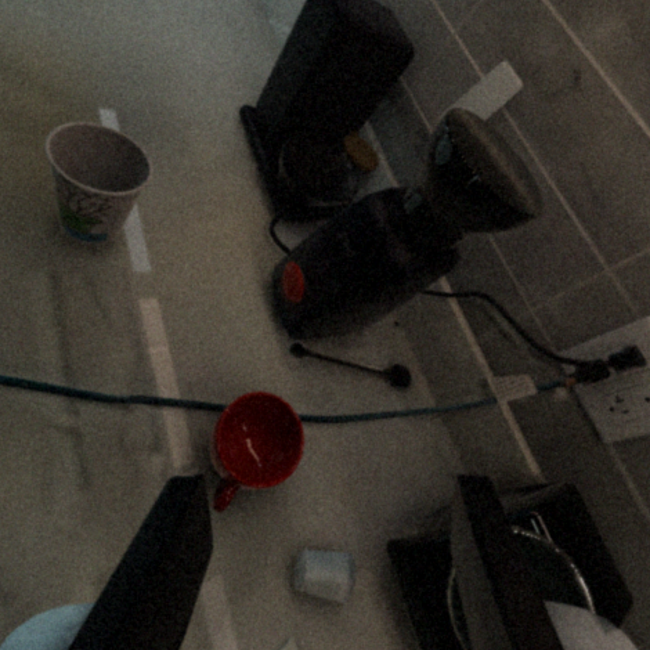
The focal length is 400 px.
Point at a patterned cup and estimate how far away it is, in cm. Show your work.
Pixel: (76, 151)
Opposite edges: (91, 123), (114, 240)
Apparent span = sqrt((114 - 91)^2 + (240 - 123)^2) = 119 px
Actual span: about 12.3 cm
Depth = focal length * actual span / apparent span = 400 * 12.3 / 119 = 41.3 cm
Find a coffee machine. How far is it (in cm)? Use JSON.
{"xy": [304, 86], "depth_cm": 59.0}
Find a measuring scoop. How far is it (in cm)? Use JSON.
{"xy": [296, 347], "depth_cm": 52.8}
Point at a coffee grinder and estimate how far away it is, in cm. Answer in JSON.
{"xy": [365, 231], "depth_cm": 46.7}
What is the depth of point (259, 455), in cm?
44.0
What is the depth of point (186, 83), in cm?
67.4
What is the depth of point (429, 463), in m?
0.58
